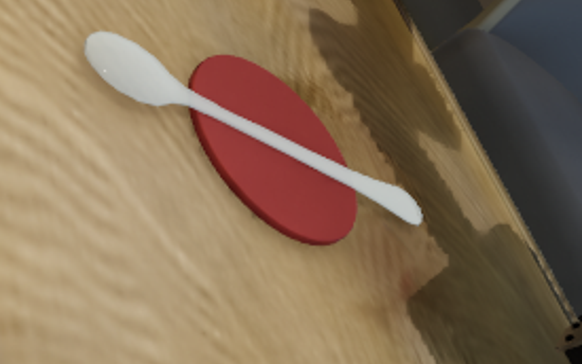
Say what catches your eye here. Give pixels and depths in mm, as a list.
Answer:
- red round coaster (295, 208): 283 mm
- plastic spoon (128, 58): 247 mm

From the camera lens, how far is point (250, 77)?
0.316m

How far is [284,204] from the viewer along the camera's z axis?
28.0 cm

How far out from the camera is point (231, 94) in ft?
0.973

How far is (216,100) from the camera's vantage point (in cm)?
28.6

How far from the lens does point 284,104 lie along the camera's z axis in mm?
324

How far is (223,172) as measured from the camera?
26.5 cm
